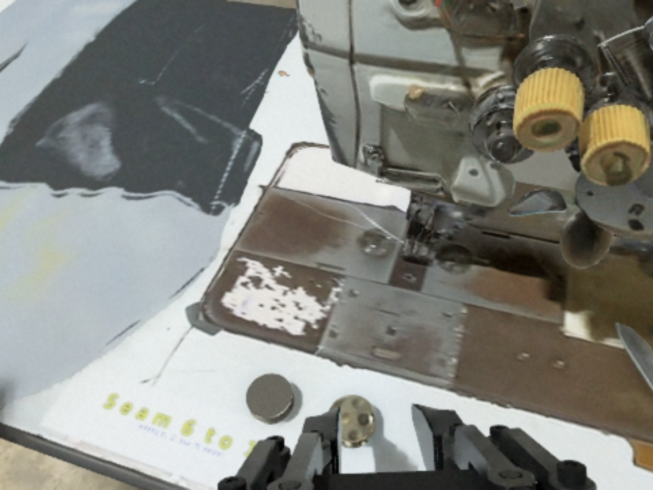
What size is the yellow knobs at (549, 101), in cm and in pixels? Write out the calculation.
Physical size ~ 2.5 cm
Opposite edges: (545, 152), (552, 68)
Size in pixels = sqrt((552 - 545)**2 + (152 - 68)**2) = 84 px
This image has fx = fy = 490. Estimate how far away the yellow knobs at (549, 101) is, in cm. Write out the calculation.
Distance from the camera = focal length * physical size / size in pixels = 490 * 2.5 / 84 = 14.6 cm
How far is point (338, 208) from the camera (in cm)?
35.8
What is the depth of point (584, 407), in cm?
25.6
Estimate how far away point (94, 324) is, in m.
0.30
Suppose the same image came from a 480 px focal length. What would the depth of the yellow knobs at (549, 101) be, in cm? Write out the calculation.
Distance from the camera = focal length * physical size / size in pixels = 480 * 2.5 / 84 = 14.3 cm
